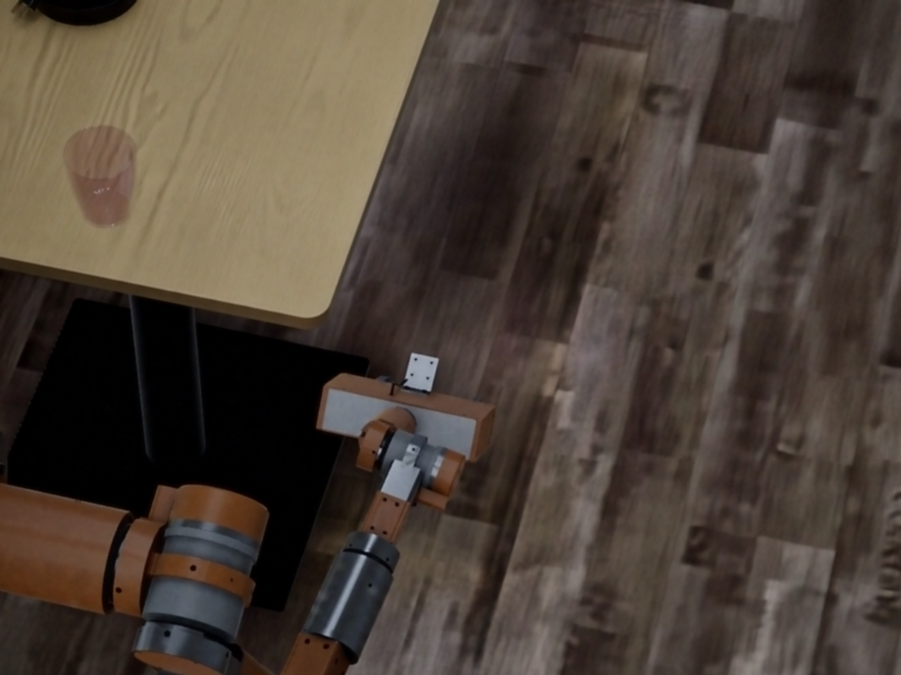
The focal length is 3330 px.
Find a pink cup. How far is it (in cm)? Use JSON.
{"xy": [90, 167], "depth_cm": 354.5}
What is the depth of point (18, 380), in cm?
432.9
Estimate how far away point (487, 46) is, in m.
4.72
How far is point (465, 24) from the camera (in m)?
4.75
